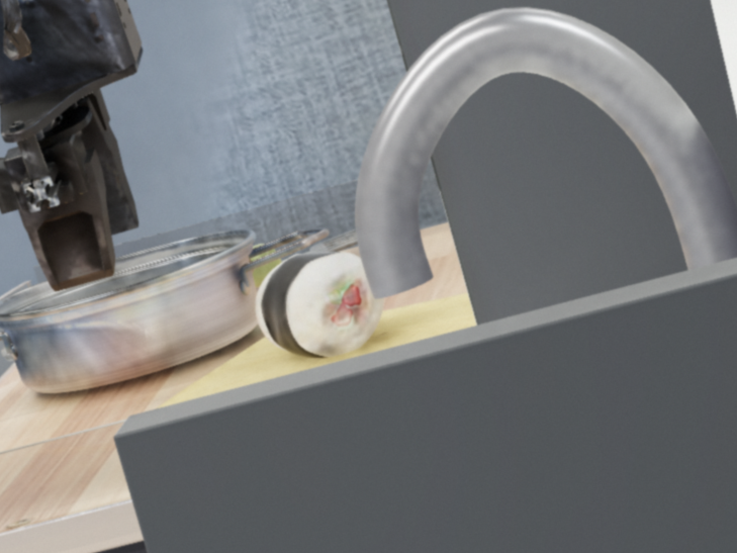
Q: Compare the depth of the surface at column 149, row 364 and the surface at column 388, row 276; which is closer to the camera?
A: the surface at column 388, row 276
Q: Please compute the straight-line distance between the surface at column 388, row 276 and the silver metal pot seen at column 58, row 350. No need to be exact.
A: roughly 0.50 meters
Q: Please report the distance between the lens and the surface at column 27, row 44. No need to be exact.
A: roughly 1.02 meters
